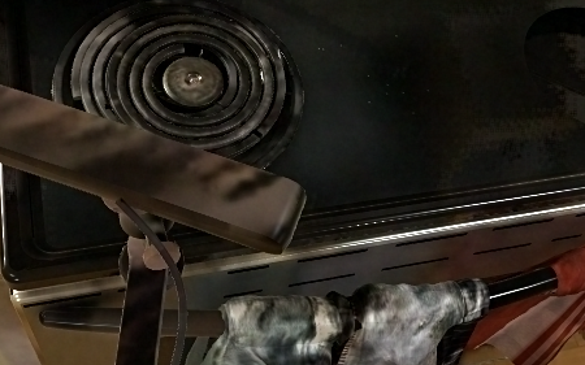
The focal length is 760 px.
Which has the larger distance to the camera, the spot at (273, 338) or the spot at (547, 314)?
The spot at (547, 314).
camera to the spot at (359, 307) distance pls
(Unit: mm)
691 millimetres.
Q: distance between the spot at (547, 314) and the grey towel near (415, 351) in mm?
232 millimetres.
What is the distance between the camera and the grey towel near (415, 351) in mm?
715 millimetres.
